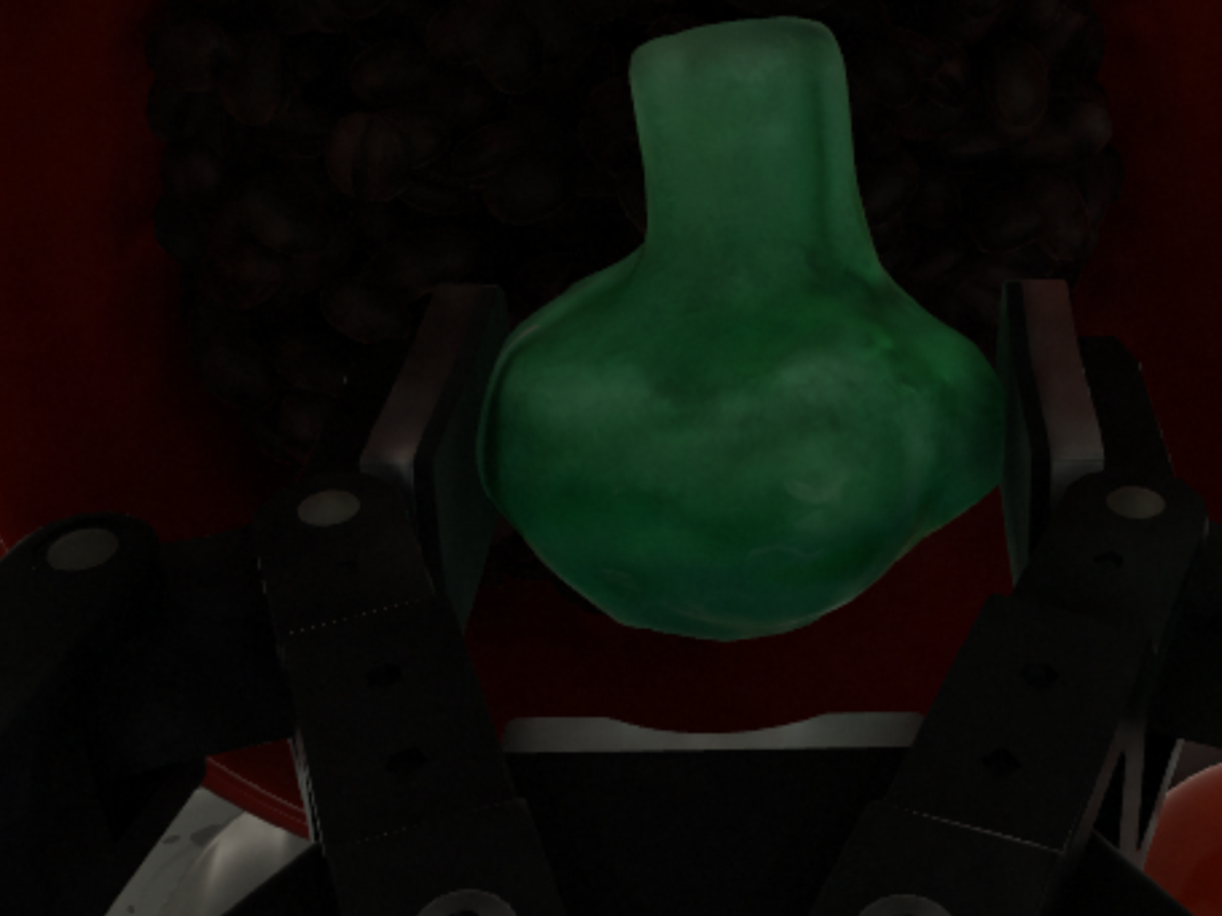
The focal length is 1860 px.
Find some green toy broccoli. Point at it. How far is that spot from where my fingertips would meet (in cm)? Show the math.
Where the fingertips would meet: pixel (753, 336), depth: about 20.4 cm
Green toy broccoli: pixel (653, 423), depth: about 17.1 cm
Forward = object depth - fingertip depth = 17.1 - 20.4 = -3.3 cm
Right of the fingertips: about -0.8 cm
Down from the fingertips: about 0.6 cm
Distance = sqrt(forward^2 + right^2 + down^2) = sqrt((-3.3)^2 + (-0.8)^2 + 0.6^2) = 3.4 cm
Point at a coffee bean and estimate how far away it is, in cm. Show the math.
Position in the image: (1027, 73)
Edges: (1016, 40), (1016, 126)
Size in the image = 126 - 40 = 86 px
Actual size: about 1.1 cm
Depth = focal length * actual size / size in the image = 1860 * 1.1 / 86 = 23.8 cm
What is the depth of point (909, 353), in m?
0.178
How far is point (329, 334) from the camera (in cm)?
22.7
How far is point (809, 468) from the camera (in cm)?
16.8
